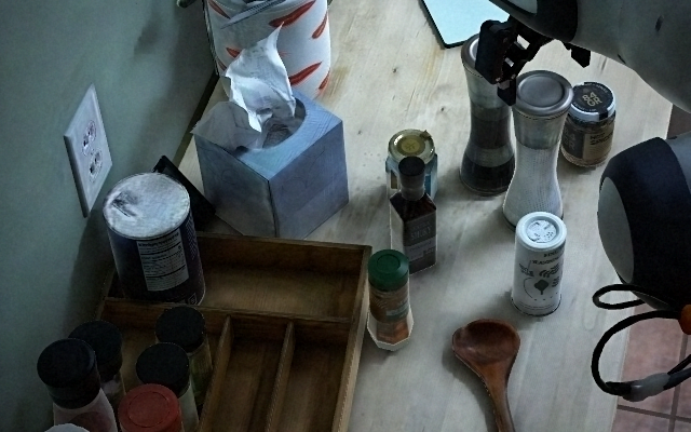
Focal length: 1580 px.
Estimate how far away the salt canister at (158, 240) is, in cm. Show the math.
True span ≈ 8.3 cm
Endpoints: (112, 249), (195, 234)
Span in the image = √((195 − 112)² + (249 − 234)²) = 84 px
Distance = focal length × true span ÷ span in the image = 1580 × 8.3 ÷ 84 = 156.1 cm
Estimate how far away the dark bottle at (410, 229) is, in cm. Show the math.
True span ≈ 4.9 cm
Endpoints: (390, 229), (435, 229)
Span in the image = 435 − 390 = 45 px
Distance = focal length × true span ÷ span in the image = 1580 × 4.9 ÷ 45 = 172.0 cm
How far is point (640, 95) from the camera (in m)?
1.835
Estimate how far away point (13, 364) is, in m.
1.460
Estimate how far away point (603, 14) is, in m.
1.096
